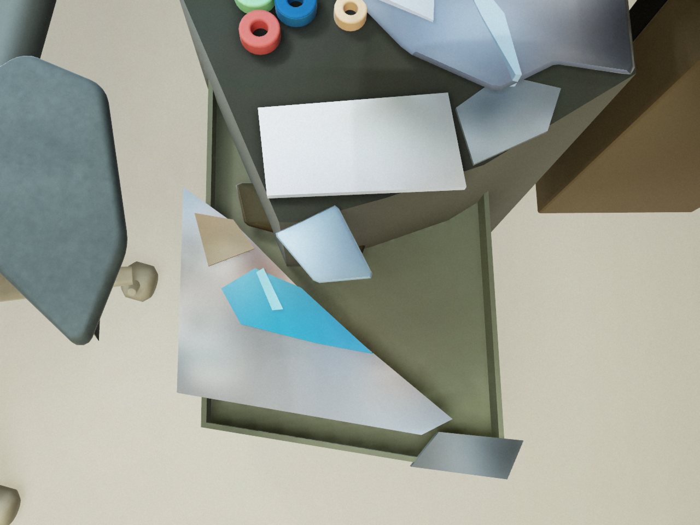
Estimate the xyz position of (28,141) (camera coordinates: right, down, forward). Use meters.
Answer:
(-0.240, -0.090, 0.550)

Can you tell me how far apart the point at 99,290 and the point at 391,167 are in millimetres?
246

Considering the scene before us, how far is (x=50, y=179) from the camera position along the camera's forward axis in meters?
0.55

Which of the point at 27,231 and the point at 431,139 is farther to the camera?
the point at 431,139

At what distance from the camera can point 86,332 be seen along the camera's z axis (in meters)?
0.53

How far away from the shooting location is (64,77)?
56.5 centimetres

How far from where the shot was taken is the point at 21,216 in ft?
1.77

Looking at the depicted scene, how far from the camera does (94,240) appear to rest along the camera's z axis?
1.765 feet

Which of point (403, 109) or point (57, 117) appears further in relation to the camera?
point (403, 109)

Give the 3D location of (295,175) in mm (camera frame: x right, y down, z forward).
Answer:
(-44, -71, 598)

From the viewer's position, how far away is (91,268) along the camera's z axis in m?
0.53

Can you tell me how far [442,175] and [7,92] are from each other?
344 millimetres

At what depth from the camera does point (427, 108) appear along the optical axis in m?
0.62

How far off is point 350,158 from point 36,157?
240 millimetres

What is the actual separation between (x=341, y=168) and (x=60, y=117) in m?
0.22

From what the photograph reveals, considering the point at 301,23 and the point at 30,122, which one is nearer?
the point at 30,122

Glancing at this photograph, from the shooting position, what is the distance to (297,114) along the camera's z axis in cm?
60.9

